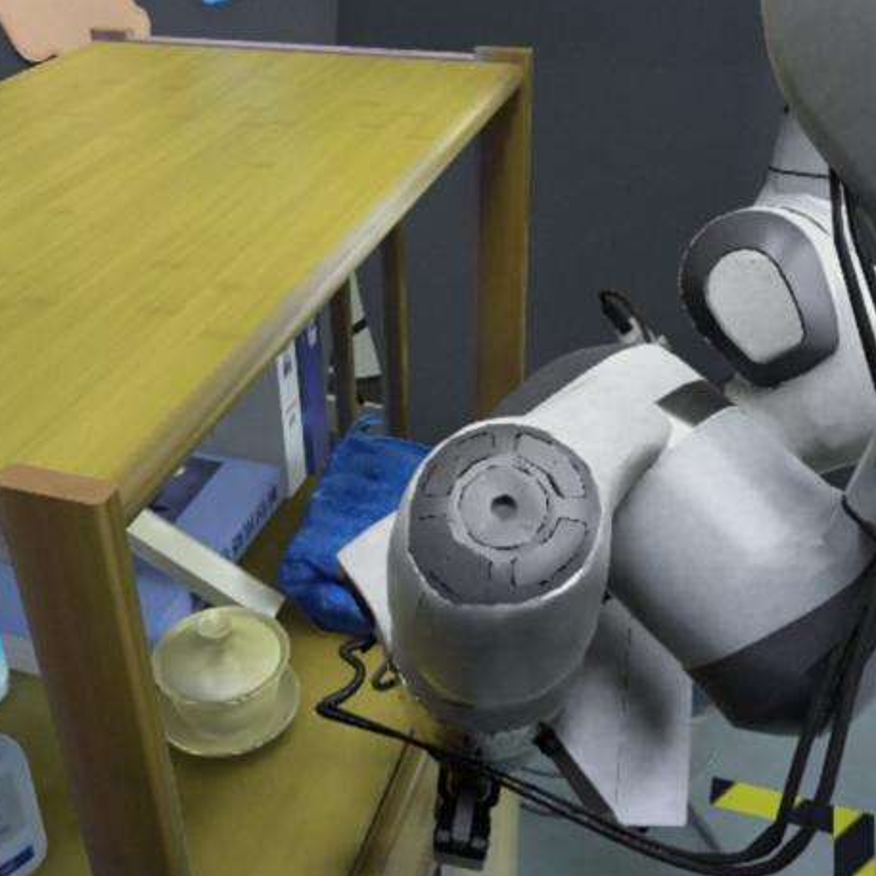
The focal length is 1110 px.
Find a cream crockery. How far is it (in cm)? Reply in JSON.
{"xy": [194, 660], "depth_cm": 73.9}
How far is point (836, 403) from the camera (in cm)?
67.4
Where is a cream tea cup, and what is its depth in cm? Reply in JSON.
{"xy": [232, 710], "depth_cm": 73.1}
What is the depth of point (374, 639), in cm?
55.7
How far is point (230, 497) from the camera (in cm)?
95.6
